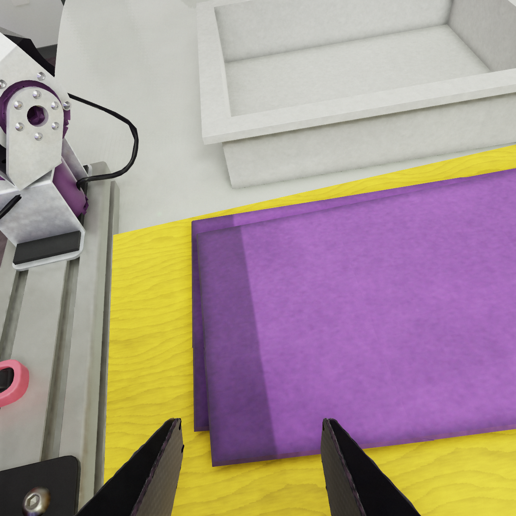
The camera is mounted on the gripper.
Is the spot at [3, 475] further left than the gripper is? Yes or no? Yes
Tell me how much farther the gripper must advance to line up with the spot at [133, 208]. 31.5 cm
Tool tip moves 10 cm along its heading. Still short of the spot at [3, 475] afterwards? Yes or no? No
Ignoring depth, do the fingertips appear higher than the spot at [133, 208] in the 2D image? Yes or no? No
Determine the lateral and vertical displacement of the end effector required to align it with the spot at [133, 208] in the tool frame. 12.3 cm left; 4.4 cm down
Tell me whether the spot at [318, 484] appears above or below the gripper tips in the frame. Below
